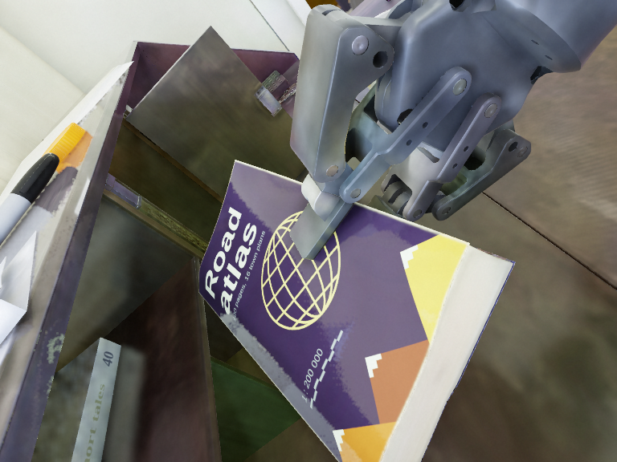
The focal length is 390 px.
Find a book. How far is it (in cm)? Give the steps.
Location: (328, 351)
Edge pixels: (300, 416), (375, 209)
Size in the image = sqrt((375 - 300)^2 + (416 - 209)^2) = 220 px
Real size ≈ 10.3 cm
Distance from the camera = focal length * real size / size in the image = 390 * 10.3 / 220 = 18.3 cm
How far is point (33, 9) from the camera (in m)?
1.04
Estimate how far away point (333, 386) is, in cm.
16.6
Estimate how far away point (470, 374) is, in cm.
28.7
